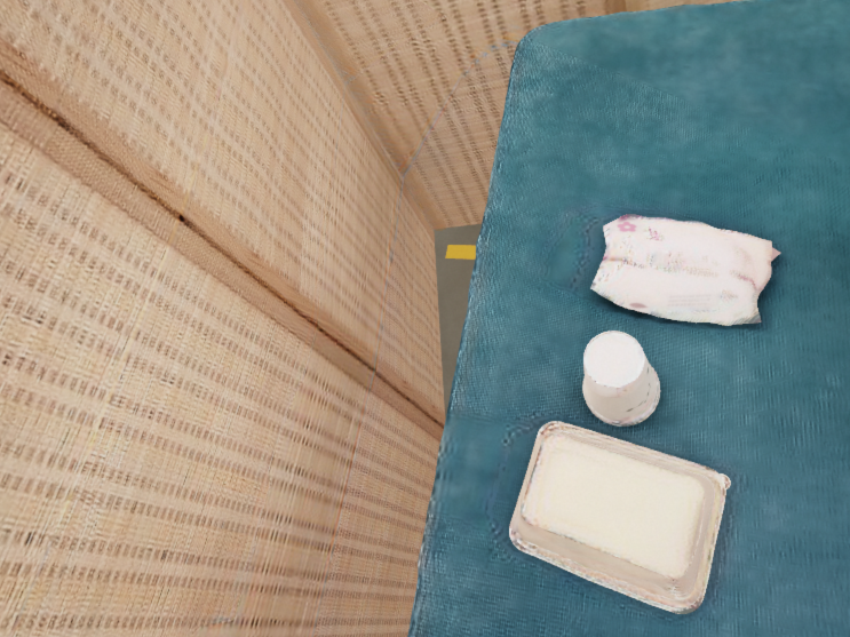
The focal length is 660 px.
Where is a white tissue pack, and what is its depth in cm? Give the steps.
Location: (735, 262)
Endpoints: (604, 253), (763, 286)
Apparent span = √((763 − 604)² + (286 − 253)²) = 162 px
Actual span ≈ 15.4 cm
Depth = focal length × actual span / apparent span = 660 × 15.4 / 162 = 62.7 cm
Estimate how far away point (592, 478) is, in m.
0.573
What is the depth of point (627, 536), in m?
0.544
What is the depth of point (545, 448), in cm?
59.6
